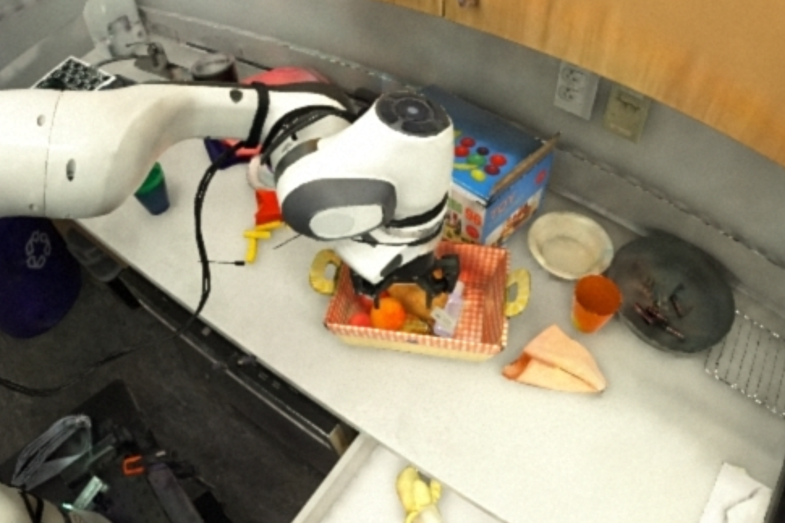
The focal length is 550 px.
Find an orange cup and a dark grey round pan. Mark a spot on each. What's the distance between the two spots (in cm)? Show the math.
Orange cup: at (593, 290), depth ≈ 89.0 cm
Dark grey round pan: at (704, 303), depth ≈ 92.4 cm
Difference across the image ≈ 23.8 cm
Depth difference = 92.4 − 89.0 = 3.4 cm
Straight-line distance = √(difference across the image² + depth difference²) = √(23.8² + 3.4²) = 24.0 cm
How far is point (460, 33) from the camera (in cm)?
91.8
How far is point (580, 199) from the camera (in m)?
1.04
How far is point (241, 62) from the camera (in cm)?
132.2
